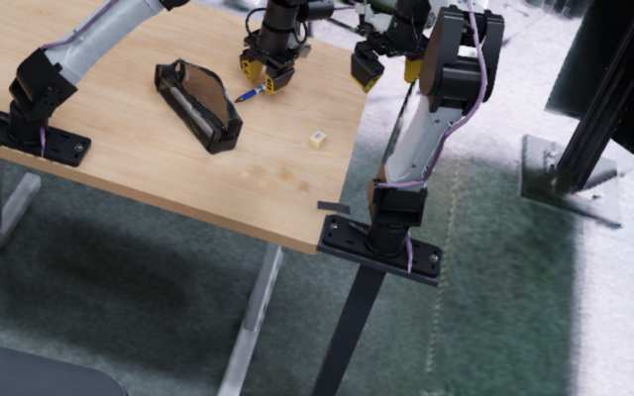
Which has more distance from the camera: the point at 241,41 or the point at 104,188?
point at 241,41

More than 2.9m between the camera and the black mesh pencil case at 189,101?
No

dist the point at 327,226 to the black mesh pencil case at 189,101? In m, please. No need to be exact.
0.3

